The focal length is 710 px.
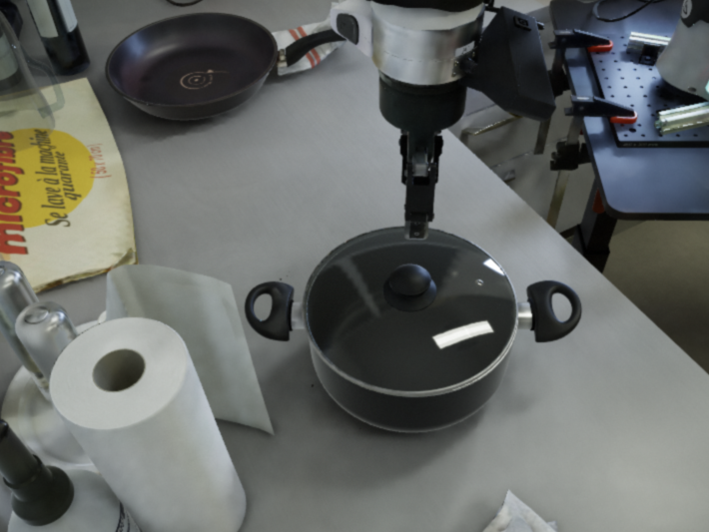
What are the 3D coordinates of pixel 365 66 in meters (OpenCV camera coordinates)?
(0.022, -0.380, 1.356)

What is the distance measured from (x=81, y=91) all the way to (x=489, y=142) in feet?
3.07

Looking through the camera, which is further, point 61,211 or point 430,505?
point 61,211

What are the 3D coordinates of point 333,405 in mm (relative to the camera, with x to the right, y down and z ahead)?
(-26, 170, 859)

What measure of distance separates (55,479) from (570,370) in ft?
1.96

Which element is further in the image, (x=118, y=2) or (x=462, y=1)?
(x=118, y=2)

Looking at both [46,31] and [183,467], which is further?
[46,31]

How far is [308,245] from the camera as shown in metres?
1.04

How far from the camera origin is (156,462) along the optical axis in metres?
0.58

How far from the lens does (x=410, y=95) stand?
1.885ft

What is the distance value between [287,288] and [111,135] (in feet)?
1.86

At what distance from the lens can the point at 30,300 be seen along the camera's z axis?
0.75 m

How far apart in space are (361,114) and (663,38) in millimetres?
521

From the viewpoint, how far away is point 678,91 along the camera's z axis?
3.754 feet

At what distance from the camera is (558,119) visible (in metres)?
1.81

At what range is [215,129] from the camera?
4.063 feet

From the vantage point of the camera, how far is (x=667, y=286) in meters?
2.16
